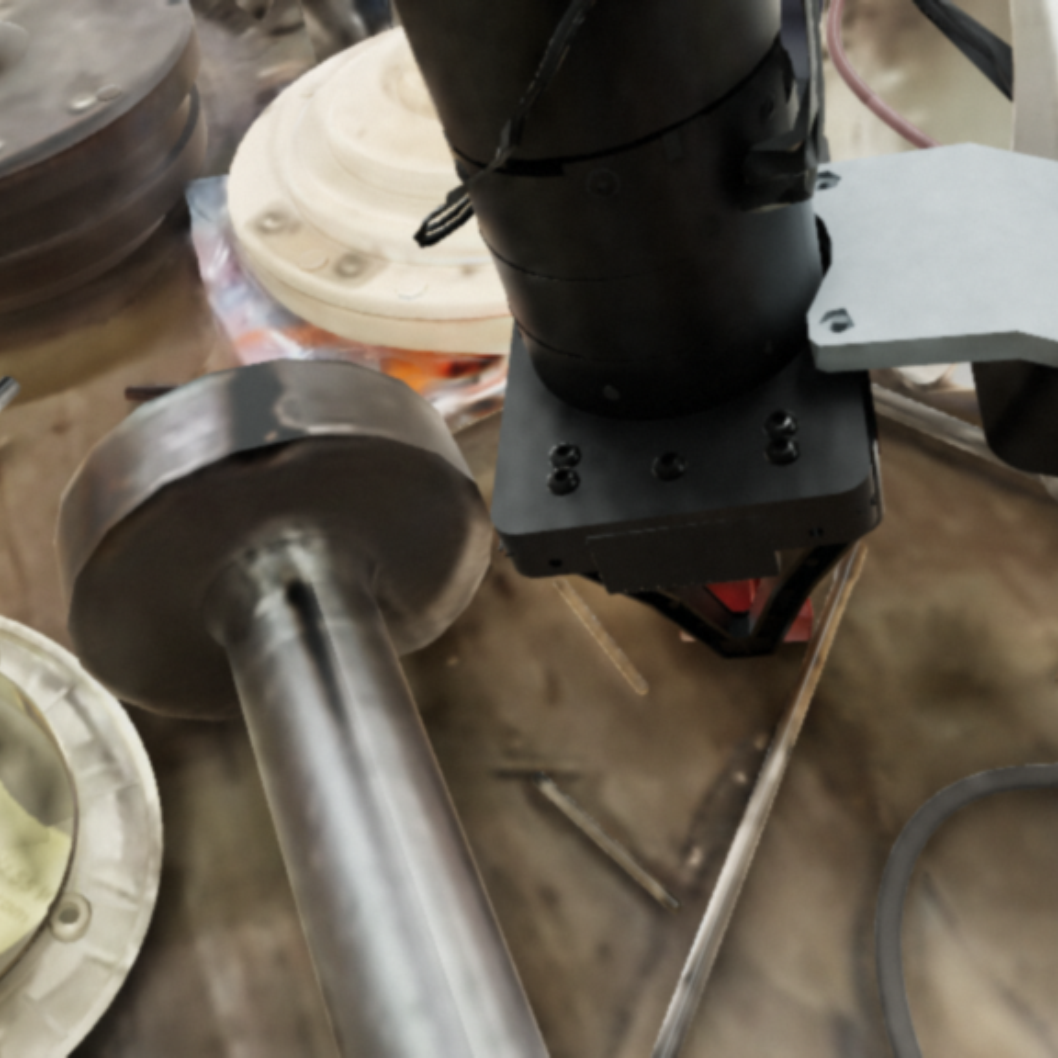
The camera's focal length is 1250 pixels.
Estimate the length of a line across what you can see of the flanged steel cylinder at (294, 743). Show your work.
Actual size ≈ 12.7 cm
Opposite edges: (254, 363), (322, 998)
Size in the image = √((322 - 254)² + (998 - 363)²) = 639 px
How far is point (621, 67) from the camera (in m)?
0.174
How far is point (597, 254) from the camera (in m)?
0.198
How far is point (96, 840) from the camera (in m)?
0.286
